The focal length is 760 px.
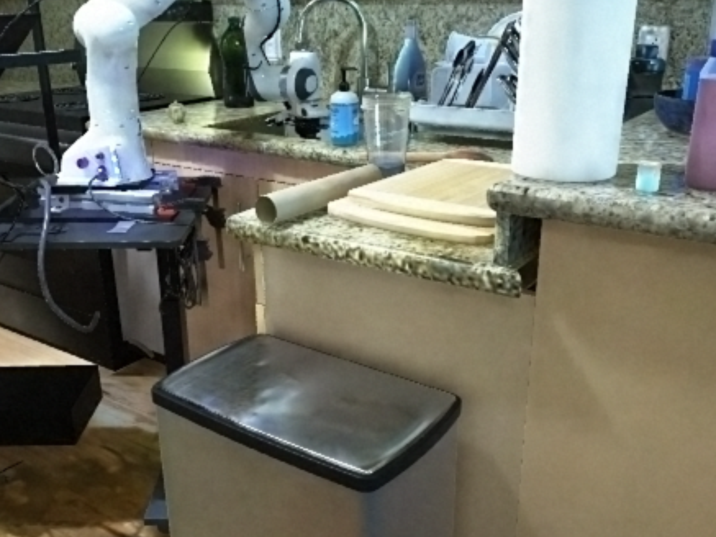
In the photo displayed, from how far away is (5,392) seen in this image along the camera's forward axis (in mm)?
2048

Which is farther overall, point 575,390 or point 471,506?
point 471,506

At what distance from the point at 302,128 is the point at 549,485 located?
1380mm

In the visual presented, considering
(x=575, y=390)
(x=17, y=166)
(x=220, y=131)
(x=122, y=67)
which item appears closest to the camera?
(x=575, y=390)

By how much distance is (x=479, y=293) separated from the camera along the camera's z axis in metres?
1.07

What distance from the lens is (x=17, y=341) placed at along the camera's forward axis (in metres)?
2.81

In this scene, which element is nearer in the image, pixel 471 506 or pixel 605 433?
pixel 605 433

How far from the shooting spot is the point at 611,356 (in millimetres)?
988

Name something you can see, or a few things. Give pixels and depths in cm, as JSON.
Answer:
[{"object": "tap", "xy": [362, 85], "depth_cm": 233.8}, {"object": "paper towel roll", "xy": [579, 36], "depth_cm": 91.3}, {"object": "wooden cutting board", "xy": [474, 234], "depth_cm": 110.2}]

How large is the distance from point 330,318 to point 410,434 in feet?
0.97

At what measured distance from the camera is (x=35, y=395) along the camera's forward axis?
2031mm

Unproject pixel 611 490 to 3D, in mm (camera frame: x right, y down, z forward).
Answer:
(350, 306, 1043)

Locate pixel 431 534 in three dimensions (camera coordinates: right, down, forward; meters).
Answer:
(0.107, 0.387, 1.094)

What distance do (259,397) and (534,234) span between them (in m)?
0.46

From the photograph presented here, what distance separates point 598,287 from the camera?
38.24 inches

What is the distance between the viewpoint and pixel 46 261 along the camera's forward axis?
8.526 feet

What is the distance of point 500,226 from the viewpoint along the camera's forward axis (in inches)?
39.53

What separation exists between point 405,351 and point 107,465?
1229 mm
